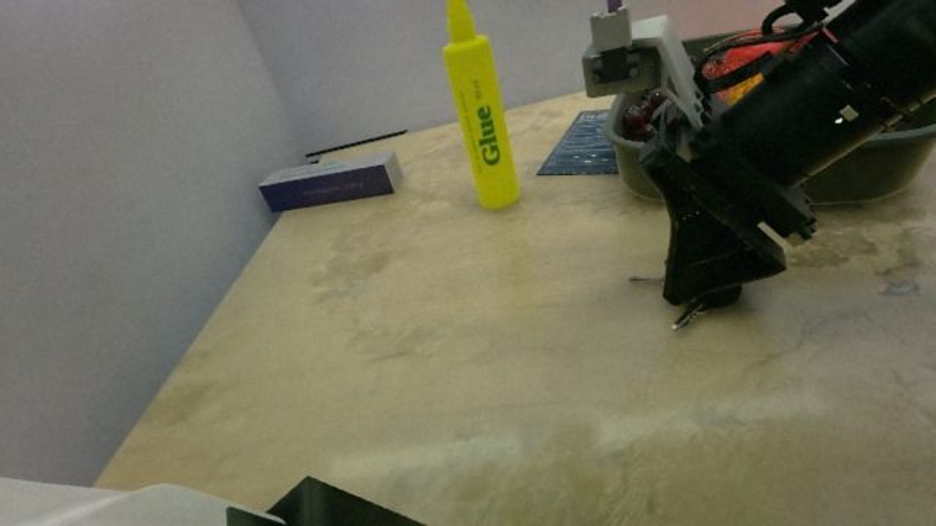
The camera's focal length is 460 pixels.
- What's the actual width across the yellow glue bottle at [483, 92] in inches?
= 1.7
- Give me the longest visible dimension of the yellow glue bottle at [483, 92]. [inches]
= 6.6
